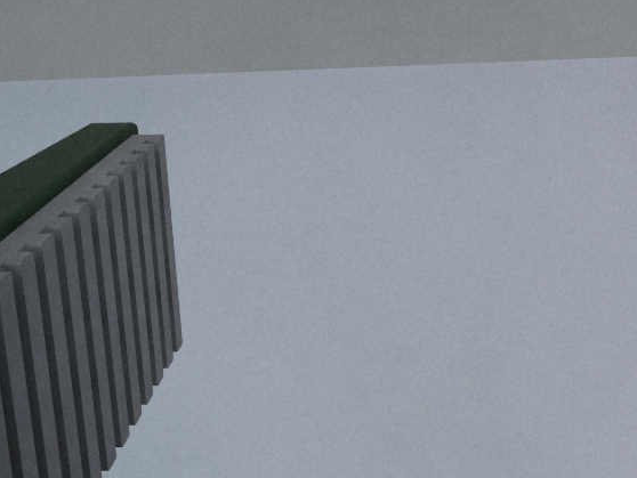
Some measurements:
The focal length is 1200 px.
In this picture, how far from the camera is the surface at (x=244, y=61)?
approximately 1085 mm
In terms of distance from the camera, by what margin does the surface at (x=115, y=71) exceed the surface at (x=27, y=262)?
approximately 1025 mm
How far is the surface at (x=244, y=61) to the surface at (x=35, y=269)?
approximately 1016 mm
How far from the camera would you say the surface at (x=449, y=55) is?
approximately 1065 mm
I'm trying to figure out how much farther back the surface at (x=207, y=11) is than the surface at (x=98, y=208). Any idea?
approximately 939 mm
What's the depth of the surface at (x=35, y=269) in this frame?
approximately 83 mm
